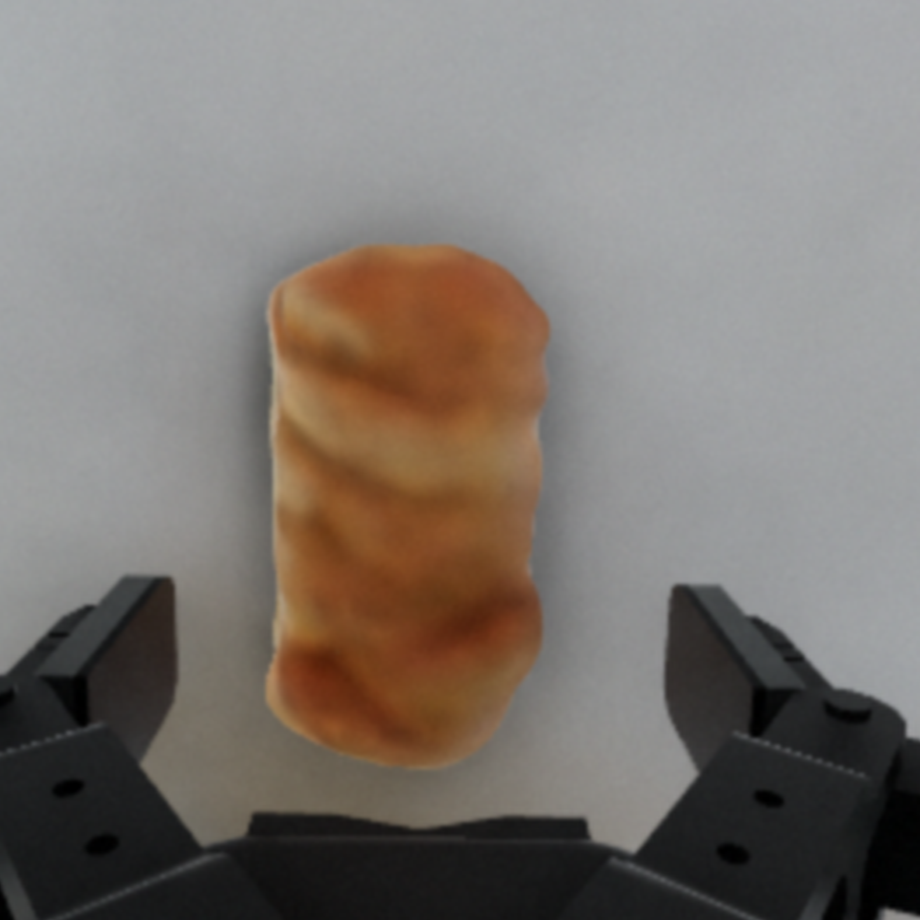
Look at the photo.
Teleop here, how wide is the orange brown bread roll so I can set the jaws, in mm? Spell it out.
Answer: Fifty-four millimetres
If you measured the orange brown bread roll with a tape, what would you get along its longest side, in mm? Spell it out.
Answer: One hundred six millimetres
